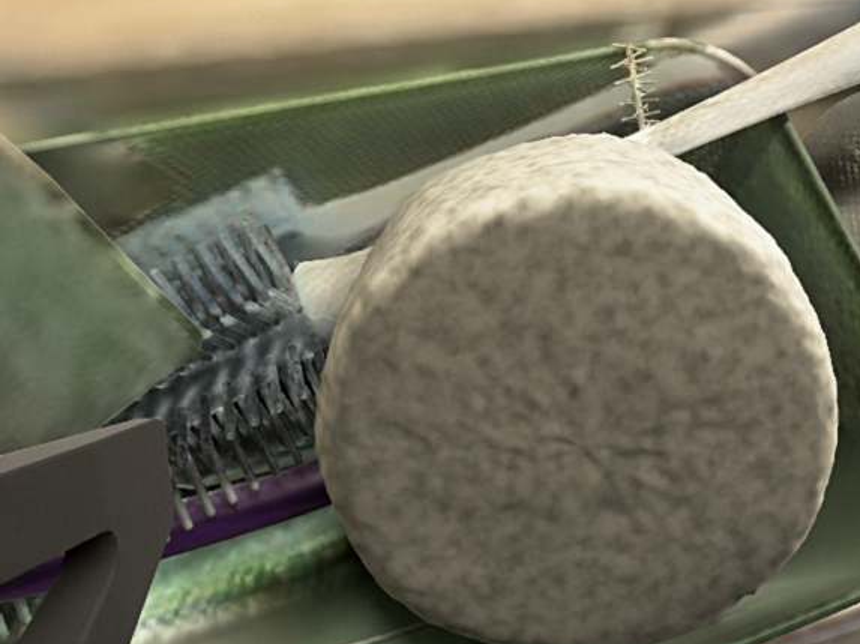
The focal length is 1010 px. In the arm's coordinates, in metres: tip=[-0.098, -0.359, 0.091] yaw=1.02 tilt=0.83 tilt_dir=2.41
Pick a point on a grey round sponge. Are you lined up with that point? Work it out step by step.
Grey round sponge: at (500, 343)
Going straight down, the gripper lands at: (518, 537)
Error right in the image ≈ -0.007 m
Error up in the image ≈ 0.024 m
Image right, in the arm's axes = (cos(yaw), sin(yaw)) = (cos(1.02), sin(1.02)) = (0.523, 0.852)
Image up, in the arm's axes = (-sin(yaw), cos(yaw)) = (-0.852, 0.523)
Move = error right × image right + error up × image up = -0.007 × (0.523, 0.852) + 0.024 × (-0.852, 0.523) = (-0.024, 0.007) m
Goal = tip + move = (-0.098, -0.359) + (-0.024, 0.007) = (-0.122, -0.352) m
Length of the move = √((-0.024)² + 0.007²) = 0.025 m
Lined up (within 0.02 m)? 0.025 ≥ 0.02, so no
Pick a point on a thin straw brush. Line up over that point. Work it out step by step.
Thin straw brush: at (631, 56)
Going straight down, the gripper lands at: (518, 537)
Error right in the image ≈ 0.017 m
Error up in the image ≈ 0.085 m
Image right, in the arm's axes = (cos(yaw), sin(yaw)) = (cos(1.02), sin(1.02)) = (0.523, 0.852)
Image up, in the arm's axes = (-sin(yaw), cos(yaw)) = (-0.852, 0.523)
Move = error right × image right + error up × image up = 0.017 × (0.523, 0.852) + 0.085 × (-0.852, 0.523) = (-0.064, 0.059) m
Goal = tip + move = (-0.098, -0.359) + (-0.064, 0.059) = (-0.162, -0.300) m
Length of the move = √((-0.064)² + 0.059²) = 0.087 m
Lined up before moving (within 0.02 m)? 0.087 ≥ 0.02, so no
